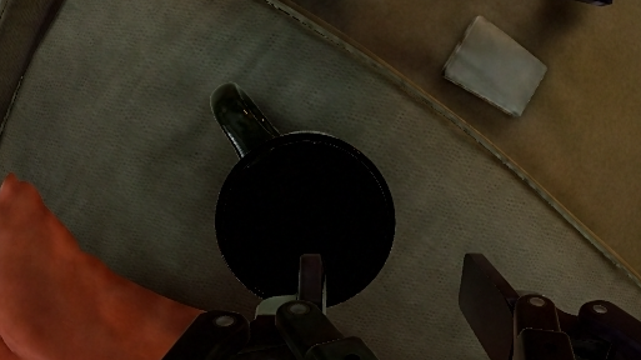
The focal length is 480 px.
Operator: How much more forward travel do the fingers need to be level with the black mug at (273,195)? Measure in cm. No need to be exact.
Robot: Roughly 14 cm ahead of the tips.
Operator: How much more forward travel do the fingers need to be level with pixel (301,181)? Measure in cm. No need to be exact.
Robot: Roughly 14 cm ahead of the tips.
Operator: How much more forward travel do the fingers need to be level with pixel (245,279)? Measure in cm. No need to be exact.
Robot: Roughly 5 cm ahead of the tips.
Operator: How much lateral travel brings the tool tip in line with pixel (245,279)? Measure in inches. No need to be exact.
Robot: For pixel (245,279): 2 in left.
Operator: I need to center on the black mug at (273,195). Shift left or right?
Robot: I'm going with left.
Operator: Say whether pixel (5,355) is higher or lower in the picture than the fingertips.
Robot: In the picture, pixel (5,355) appears lower than the fingertips.
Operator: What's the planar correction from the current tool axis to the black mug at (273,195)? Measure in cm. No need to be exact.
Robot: You'd move 5 cm left and 1 cm down.
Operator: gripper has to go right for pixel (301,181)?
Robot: nope
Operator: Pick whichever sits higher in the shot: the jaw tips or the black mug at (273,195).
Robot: In the shot, the black mug at (273,195) appears higher than the jaw tips.
